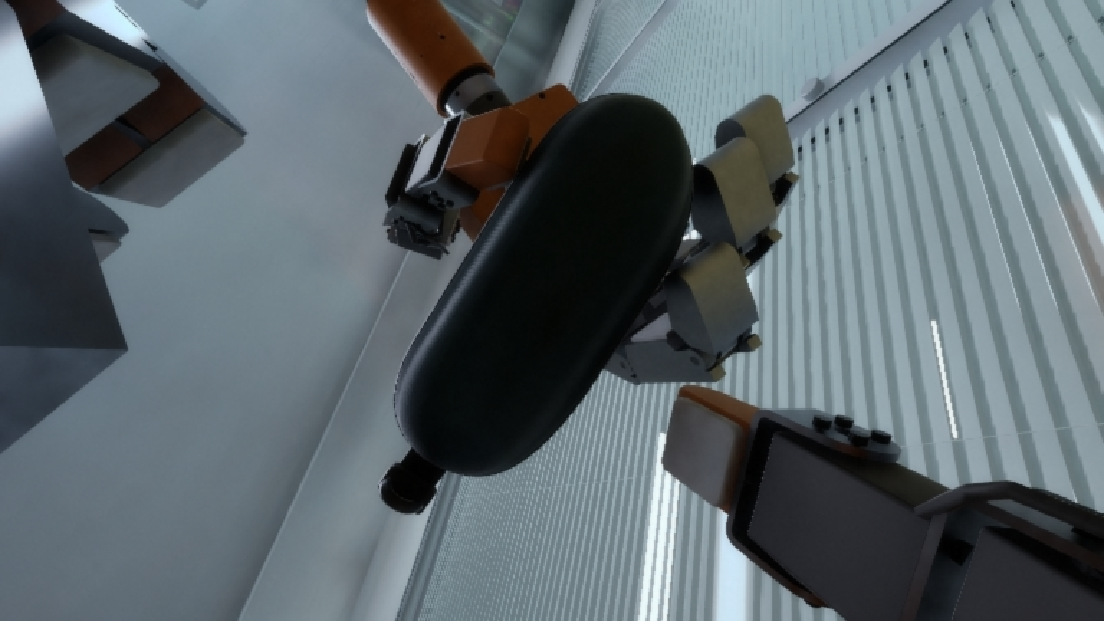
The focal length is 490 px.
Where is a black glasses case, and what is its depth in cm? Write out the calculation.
Position in the image: (588, 220)
Endpoints: (400, 513), (667, 109)
Apparent size = sqrt((667 - 400)^2 + (513 - 109)^2) = 484 px
Real size: about 17.4 cm
Distance from the camera = focal length * real size / apparent size = 490 * 17.4 / 484 = 17.6 cm
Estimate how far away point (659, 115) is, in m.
0.178
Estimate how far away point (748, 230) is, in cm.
21.2
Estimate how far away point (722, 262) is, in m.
0.197
